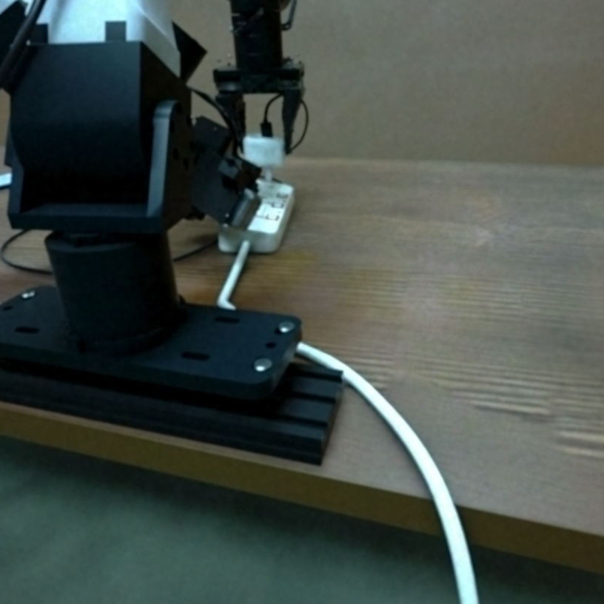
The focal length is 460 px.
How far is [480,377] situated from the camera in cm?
30.3

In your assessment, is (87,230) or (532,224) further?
(532,224)

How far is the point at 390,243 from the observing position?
1.708 ft

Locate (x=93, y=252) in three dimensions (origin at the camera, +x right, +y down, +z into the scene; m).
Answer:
(-0.100, -0.024, 0.222)

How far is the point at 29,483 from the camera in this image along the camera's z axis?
1.153 metres

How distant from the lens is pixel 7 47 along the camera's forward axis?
0.352 meters

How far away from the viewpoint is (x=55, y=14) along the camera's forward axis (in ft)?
0.715

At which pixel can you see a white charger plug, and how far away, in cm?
(252, 142), 57.9 cm

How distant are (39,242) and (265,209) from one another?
270 millimetres

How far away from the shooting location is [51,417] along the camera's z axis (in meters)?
0.280

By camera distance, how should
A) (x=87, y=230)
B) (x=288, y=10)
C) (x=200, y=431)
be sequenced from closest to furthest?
(x=87, y=230)
(x=200, y=431)
(x=288, y=10)

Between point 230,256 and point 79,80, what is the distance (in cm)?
29.0

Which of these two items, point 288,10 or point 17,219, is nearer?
point 17,219

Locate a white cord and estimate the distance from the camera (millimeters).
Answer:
(449, 519), 208 millimeters

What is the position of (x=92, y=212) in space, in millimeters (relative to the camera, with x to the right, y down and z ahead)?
(-104, -44, 231)

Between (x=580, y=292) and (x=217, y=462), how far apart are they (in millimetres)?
341

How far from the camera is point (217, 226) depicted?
58.6cm

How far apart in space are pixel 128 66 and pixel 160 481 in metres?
1.123

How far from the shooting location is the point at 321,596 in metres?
0.900
